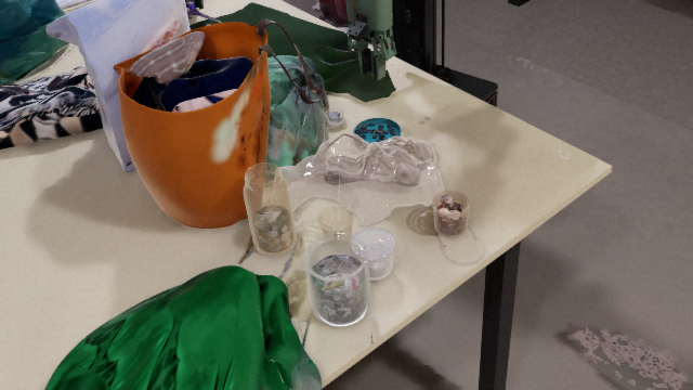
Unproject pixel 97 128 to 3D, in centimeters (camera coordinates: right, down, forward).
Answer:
(-56.7, -15.2, 169.2)

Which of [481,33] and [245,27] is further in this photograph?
[481,33]

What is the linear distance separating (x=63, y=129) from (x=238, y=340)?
825mm

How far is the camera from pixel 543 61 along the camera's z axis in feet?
11.013

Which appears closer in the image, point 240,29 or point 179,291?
point 179,291

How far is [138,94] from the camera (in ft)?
4.443

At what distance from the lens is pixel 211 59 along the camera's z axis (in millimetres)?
1414

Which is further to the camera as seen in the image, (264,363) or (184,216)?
(184,216)

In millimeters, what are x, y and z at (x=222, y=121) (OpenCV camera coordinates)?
(-202, -119, 1206)

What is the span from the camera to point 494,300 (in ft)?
5.475

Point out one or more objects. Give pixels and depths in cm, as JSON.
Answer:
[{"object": "orange tote bag", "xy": [184, 167], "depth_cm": 124.7}]

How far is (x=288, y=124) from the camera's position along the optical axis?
1492 mm

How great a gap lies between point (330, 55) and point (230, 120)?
68.5 cm

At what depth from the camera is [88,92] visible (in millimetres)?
1665

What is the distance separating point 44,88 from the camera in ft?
5.831

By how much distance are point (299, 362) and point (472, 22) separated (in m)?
2.870

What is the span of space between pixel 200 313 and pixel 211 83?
398mm

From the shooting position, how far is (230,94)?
1214 mm
